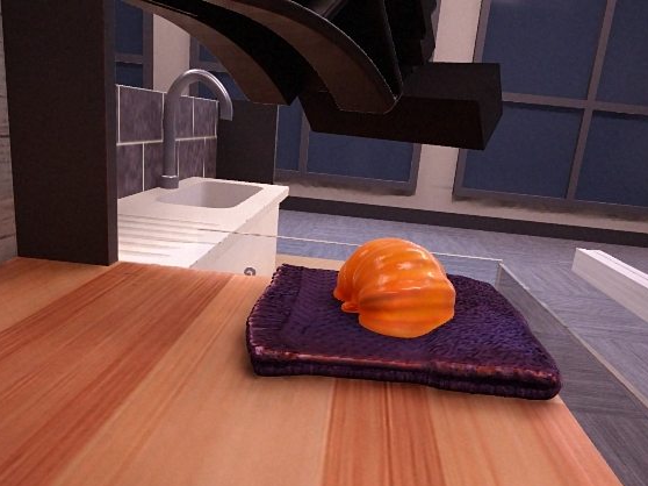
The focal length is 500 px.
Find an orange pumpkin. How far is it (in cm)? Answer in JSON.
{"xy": [393, 300], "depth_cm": 18.5}
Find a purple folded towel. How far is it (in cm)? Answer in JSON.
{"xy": [281, 320], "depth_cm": 18.7}
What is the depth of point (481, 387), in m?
0.17
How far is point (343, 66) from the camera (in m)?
0.15
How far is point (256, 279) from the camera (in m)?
0.26
